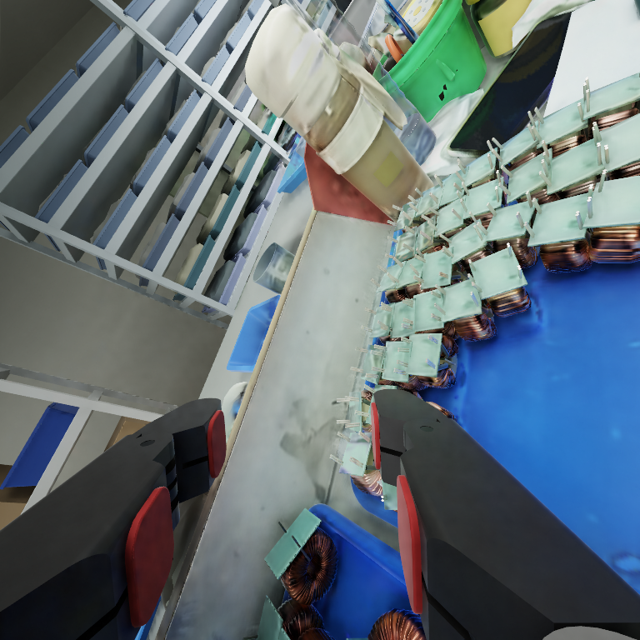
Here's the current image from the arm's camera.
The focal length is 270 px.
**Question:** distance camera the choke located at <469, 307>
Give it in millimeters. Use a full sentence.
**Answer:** In this image, the depth of the choke located at <469, 307> is roughly 197 mm.

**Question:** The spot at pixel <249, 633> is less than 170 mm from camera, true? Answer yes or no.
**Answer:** no

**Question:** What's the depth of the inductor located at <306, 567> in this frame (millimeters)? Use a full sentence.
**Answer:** The camera sees the inductor located at <306, 567> at a depth of 221 mm.

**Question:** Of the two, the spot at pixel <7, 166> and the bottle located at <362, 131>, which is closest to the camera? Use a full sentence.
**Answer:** Comparing the spot at pixel <7, 166> with the bottle located at <362, 131>, the nearer to the camera is the bottle located at <362, 131>.

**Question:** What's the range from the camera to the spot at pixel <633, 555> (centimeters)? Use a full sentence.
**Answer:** The spot at pixel <633, 555> lies at roughly 12.7 cm from the camera.

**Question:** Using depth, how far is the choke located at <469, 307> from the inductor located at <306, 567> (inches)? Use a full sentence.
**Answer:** The segment joining the choke located at <469, 307> and the inductor located at <306, 567> has a length of 9.7 in.

